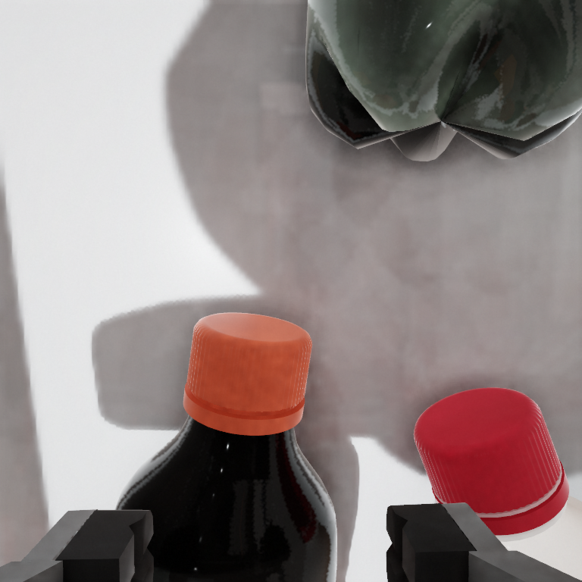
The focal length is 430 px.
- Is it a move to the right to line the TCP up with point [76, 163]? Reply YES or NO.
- NO
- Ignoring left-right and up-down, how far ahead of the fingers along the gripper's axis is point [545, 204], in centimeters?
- It's 4.3 cm.
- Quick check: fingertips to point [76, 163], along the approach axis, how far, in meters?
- About 0.056 m.
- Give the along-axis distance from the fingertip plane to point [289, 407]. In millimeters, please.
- Roughly 17 mm ahead of the tips.
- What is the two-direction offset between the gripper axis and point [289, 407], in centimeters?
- The in-plane displacement from the gripper axis to point [289, 407] amounts to 0.4 cm to the right and 2.1 cm up.
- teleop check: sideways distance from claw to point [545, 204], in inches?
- Around 3.2 in to the right.
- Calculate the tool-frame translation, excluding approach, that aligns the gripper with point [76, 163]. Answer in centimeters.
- Shift 6.2 cm to the left and 8.7 cm up.
